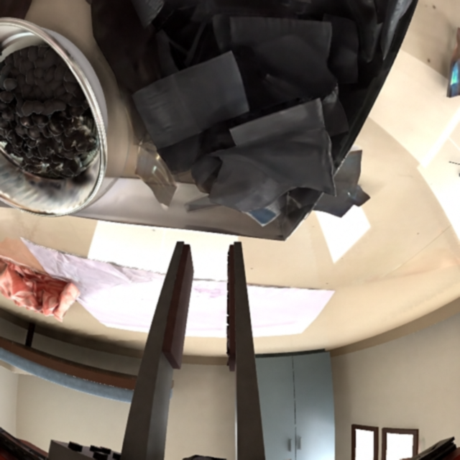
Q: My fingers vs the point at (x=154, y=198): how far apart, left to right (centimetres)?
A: Centering the tool tip on the point at (x=154, y=198) calls for a sideways translation of 6.9 centimetres to the left.
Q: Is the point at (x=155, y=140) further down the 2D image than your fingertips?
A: No.
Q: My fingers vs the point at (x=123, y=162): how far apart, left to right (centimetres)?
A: Centering the tool tip on the point at (x=123, y=162) calls for a sideways translation of 9.9 centimetres to the left.
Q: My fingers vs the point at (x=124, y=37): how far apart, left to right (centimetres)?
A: Centering the tool tip on the point at (x=124, y=37) calls for a sideways translation of 6.1 centimetres to the left.
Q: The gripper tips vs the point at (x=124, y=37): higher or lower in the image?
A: In the image, the gripper tips appear lower than the point at (x=124, y=37).
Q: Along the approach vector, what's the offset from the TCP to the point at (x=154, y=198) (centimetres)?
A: The approach depth from the fingertips to the point at (x=154, y=198) is about 12.4 centimetres.
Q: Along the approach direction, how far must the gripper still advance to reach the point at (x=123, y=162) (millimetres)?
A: In the pointing direction, the distance still to close between the jaws and the point at (x=123, y=162) is 129 millimetres.
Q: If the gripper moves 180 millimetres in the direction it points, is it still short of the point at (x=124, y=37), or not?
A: no
